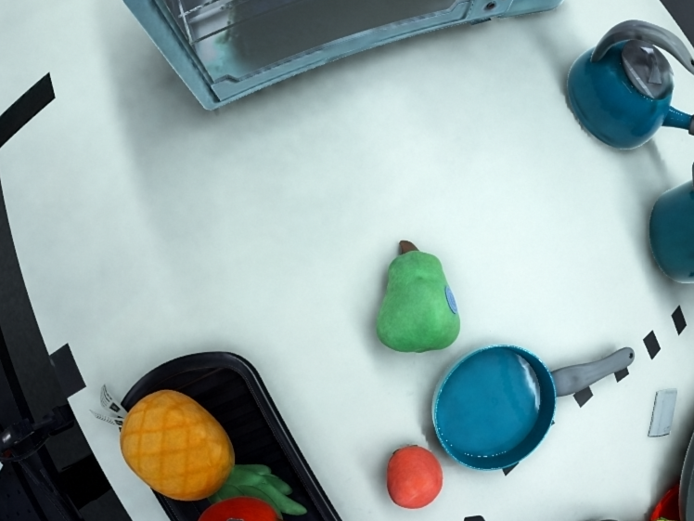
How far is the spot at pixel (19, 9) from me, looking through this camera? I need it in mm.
408mm
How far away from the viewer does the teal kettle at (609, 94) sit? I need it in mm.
327mm
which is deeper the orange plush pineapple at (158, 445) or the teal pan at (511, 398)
The teal pan
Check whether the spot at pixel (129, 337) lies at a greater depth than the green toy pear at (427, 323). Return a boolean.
True
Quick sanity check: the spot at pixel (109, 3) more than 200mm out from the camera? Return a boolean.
True
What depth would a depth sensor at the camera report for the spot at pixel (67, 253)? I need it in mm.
370mm
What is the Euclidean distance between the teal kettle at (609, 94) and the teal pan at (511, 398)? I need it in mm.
308mm
